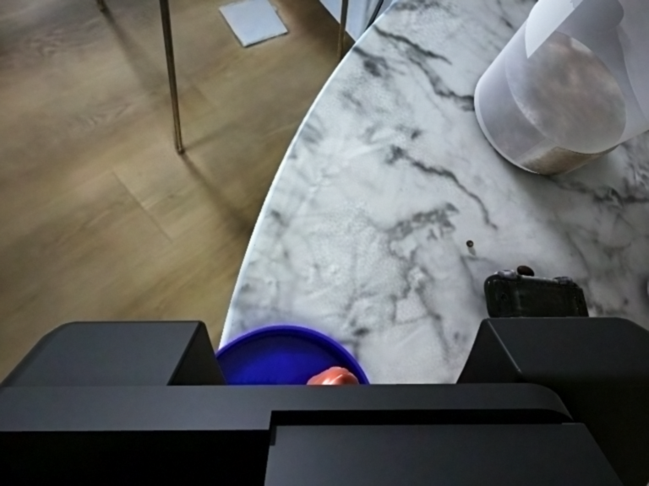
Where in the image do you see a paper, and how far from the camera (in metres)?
(262, 22), 1.173 metres

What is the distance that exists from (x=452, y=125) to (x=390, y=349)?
150 millimetres

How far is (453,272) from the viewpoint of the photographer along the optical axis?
0.745 feet

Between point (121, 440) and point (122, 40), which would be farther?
point (122, 40)

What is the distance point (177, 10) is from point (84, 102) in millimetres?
379

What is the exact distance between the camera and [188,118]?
1.016 metres

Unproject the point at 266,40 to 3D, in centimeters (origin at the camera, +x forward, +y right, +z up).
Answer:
(116.0, -16.6, 58.2)

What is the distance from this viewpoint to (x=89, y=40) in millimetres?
1011

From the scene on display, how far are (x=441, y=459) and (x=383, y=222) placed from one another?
0.194m

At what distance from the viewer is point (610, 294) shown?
0.828 ft

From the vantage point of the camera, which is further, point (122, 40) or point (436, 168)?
point (122, 40)

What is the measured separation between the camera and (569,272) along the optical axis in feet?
0.818

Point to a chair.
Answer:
(166, 2)

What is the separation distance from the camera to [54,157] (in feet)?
2.948

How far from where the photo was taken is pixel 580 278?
250mm

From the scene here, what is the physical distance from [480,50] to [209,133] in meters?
0.843

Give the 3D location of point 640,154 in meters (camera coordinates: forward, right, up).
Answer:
(0.301, 0.235, 0.066)

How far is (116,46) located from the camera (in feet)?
3.363

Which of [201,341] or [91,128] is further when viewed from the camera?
[91,128]
